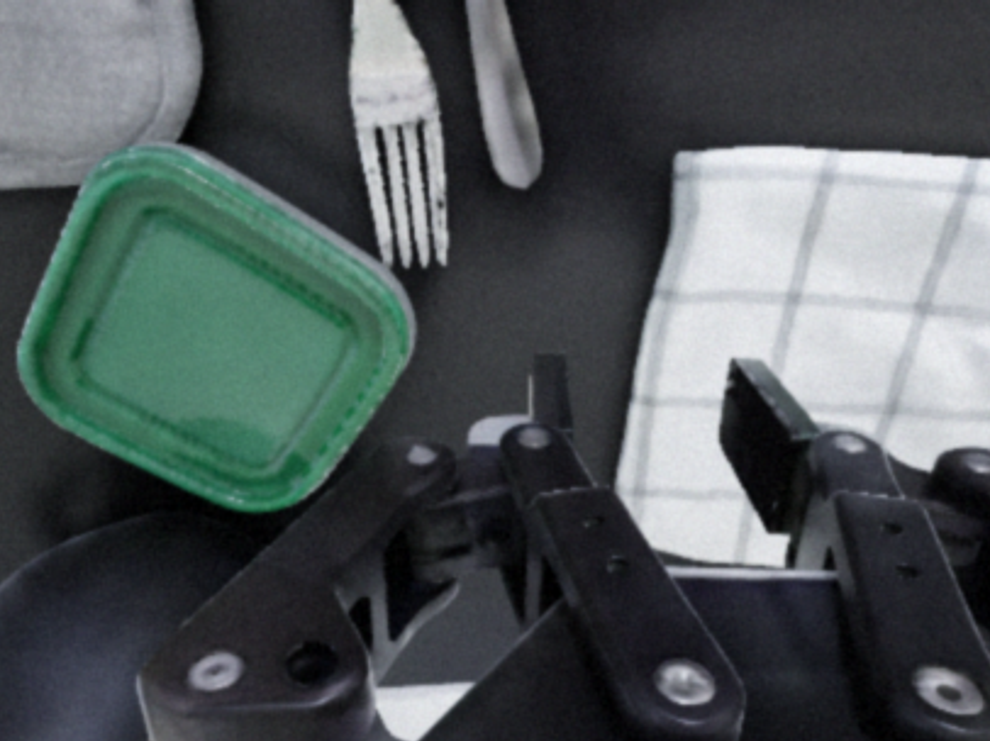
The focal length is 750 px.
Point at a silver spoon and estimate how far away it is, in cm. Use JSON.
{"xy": [493, 40], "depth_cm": 18.9}
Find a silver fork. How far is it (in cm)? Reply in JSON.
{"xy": [381, 57], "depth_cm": 19.4}
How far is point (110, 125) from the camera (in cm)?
19.6
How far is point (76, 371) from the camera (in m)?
0.21
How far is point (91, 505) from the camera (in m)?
0.27
